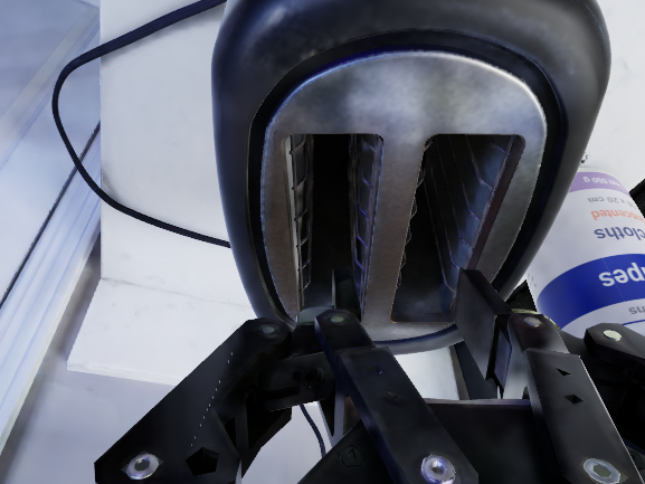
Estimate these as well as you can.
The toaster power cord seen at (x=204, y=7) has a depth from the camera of 30.6 cm.
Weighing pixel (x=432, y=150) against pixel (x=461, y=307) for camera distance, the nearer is pixel (x=461, y=307).
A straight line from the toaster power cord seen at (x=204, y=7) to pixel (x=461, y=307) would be 26.3 cm long.
